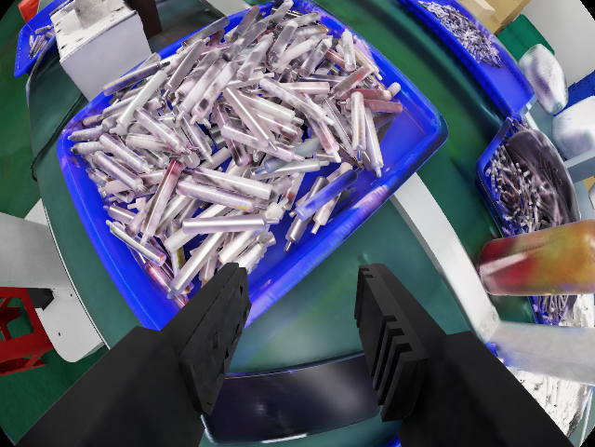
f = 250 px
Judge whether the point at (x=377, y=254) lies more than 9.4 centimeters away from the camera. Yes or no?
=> Yes
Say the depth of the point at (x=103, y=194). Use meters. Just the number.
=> 0.173
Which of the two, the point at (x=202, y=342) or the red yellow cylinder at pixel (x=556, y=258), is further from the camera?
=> red yellow cylinder at pixel (x=556, y=258)
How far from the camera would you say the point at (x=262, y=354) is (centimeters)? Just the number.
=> 18.8
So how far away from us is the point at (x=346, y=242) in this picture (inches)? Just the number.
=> 8.6
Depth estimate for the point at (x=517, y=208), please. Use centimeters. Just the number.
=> 22.6
